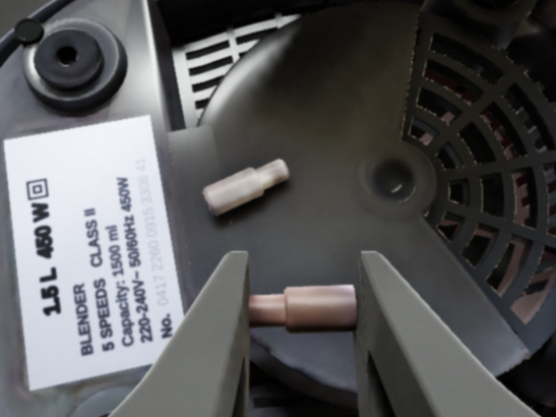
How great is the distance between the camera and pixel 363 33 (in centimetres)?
13.8

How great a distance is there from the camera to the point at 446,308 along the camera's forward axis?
0.400 ft

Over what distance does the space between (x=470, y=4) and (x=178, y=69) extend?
0.277 feet

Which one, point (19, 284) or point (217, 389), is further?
point (19, 284)

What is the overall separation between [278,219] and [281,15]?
3.14 inches

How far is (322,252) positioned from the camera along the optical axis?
4.90 inches

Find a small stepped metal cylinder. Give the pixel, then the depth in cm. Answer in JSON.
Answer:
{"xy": [323, 314], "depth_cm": 8.5}

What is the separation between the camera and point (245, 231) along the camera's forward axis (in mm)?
126

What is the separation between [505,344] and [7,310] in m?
0.107

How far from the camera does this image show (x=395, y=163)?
0.130m

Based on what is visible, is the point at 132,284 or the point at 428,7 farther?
the point at 428,7

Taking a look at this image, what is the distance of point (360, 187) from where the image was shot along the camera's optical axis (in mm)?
128

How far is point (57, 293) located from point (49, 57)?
54 mm

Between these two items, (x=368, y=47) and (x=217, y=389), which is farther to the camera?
(x=368, y=47)

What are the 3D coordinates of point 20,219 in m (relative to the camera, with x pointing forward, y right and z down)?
(0.125, -0.058, 0.002)

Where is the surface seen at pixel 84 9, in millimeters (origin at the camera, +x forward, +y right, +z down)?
(140, -48, -50)

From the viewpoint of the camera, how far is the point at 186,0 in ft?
0.533

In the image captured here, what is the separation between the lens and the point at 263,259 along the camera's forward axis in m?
0.124
